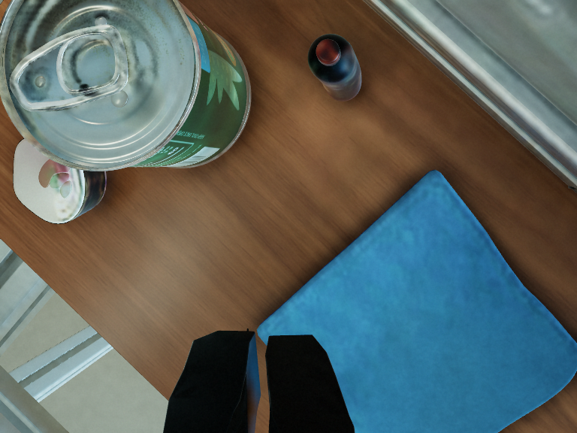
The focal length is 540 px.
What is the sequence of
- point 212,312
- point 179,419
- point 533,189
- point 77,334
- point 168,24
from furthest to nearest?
point 77,334
point 212,312
point 533,189
point 168,24
point 179,419

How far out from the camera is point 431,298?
0.780 feet

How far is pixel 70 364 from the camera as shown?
629mm

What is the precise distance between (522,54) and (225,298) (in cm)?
16.3

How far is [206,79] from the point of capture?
18.1 cm

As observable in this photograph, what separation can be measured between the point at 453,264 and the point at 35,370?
0.512 meters

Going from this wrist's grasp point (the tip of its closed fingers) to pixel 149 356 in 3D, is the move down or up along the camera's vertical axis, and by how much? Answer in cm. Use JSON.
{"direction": "down", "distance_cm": 3.3}

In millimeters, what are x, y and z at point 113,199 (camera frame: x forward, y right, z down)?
(261, -85, -8)

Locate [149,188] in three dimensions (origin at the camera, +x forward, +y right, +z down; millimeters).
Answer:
(258, -66, -13)

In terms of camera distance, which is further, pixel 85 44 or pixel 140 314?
pixel 140 314

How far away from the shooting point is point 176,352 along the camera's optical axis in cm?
26.4

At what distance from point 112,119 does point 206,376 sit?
97mm

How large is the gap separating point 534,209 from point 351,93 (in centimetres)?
9.5

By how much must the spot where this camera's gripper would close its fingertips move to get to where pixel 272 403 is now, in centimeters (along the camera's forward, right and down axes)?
(-2.9, 0.3, 0.3)

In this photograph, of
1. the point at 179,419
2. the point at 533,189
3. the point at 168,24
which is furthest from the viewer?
the point at 533,189

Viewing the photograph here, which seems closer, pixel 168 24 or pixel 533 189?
pixel 168 24

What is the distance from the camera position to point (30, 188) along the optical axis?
0.768 ft

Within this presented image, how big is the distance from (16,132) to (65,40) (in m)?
0.113

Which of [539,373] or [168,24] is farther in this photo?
[539,373]

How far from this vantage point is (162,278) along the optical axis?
261 millimetres

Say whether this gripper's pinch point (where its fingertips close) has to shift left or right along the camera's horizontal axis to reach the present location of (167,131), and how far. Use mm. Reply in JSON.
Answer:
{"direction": "left", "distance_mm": 32}

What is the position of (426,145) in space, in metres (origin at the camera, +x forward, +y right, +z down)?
(0.238, 0.061, -0.031)

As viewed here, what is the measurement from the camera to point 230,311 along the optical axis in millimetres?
258

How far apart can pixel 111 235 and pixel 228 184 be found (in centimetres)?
6.4

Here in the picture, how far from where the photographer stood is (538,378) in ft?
0.770

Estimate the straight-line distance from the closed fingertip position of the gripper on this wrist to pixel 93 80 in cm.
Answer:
10.4

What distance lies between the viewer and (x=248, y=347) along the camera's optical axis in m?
0.125
